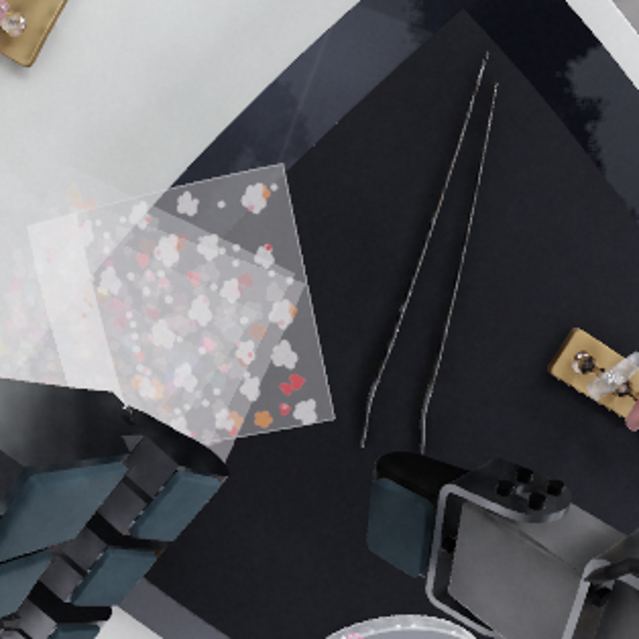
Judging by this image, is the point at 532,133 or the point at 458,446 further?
the point at 458,446

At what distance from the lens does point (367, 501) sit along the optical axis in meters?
0.225

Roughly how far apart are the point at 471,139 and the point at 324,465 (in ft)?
0.455

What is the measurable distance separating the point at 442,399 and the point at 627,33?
0.566 ft

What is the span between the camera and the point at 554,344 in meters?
0.214

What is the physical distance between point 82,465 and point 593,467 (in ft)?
0.712

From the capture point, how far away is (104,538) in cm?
12.9

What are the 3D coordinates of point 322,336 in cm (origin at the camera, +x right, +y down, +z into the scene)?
(0.1, 0.6, 21.0)

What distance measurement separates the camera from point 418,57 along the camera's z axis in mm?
189

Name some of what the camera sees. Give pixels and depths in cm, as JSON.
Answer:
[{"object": "colorful sticker sheet", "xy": [3, 336], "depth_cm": 20.4}, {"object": "wooden strip", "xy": [583, 363], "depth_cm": 20.5}]

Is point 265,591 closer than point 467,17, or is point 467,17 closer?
point 467,17

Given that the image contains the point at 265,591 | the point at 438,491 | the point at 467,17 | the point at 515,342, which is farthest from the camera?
the point at 265,591

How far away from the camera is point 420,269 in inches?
8.11

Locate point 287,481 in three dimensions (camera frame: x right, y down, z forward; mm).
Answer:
(-13, 66, 222)

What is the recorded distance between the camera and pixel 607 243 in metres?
0.206

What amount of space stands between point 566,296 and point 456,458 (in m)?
0.080

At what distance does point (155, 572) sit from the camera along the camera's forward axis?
0.231 meters

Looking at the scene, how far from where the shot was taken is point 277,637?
0.789 ft
